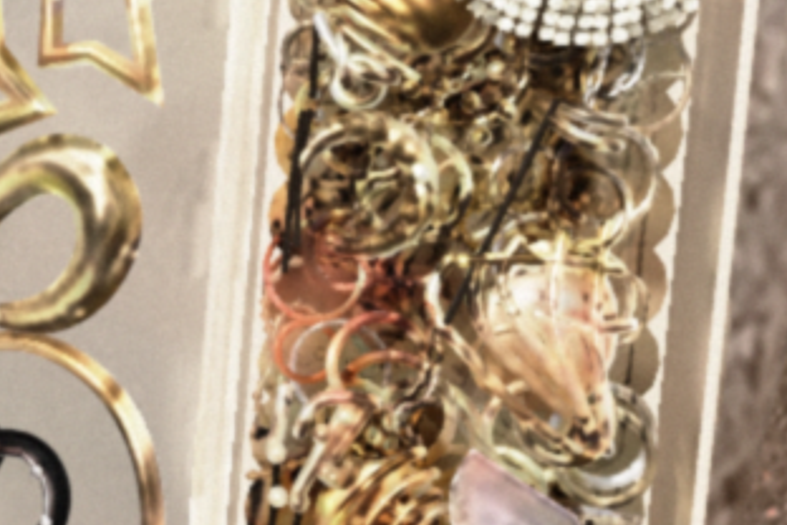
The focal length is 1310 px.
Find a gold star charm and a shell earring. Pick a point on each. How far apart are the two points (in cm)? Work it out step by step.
Gold star charm: at (56, 51), depth ≈ 20.5 cm
Shell earring: at (523, 281), depth ≈ 20.6 cm
Difference across the image ≈ 8.2 cm
Depth difference = 20.6 − 20.5 = 0.1 cm
Straight-line distance = √(difference across the image² + depth difference²) = √(8.2² + 0.1²) = 8.2 cm
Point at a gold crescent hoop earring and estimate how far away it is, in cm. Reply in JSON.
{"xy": [102, 172], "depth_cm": 20.1}
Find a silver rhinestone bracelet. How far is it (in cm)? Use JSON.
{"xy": [583, 3], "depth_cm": 19.4}
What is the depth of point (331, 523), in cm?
20.4
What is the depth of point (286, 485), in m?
0.219
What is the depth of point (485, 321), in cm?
20.5
